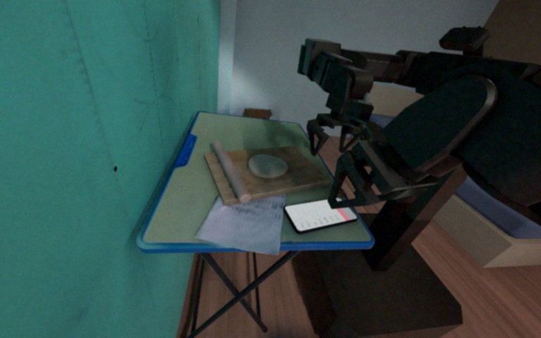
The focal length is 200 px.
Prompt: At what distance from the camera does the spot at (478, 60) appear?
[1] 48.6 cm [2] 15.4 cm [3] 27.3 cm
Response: 1

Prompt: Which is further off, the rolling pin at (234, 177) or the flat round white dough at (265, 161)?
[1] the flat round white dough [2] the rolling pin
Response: 1

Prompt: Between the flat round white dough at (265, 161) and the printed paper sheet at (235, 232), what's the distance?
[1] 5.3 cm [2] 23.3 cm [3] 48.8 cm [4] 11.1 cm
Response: 2

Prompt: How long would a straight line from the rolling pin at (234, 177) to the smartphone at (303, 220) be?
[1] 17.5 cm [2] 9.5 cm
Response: 1

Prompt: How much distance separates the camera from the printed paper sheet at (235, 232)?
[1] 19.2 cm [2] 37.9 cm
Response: 2

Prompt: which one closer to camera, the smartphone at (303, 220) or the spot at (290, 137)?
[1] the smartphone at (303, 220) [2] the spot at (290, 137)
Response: 1

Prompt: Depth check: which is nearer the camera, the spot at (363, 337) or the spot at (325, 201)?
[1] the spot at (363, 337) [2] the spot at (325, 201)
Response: 2

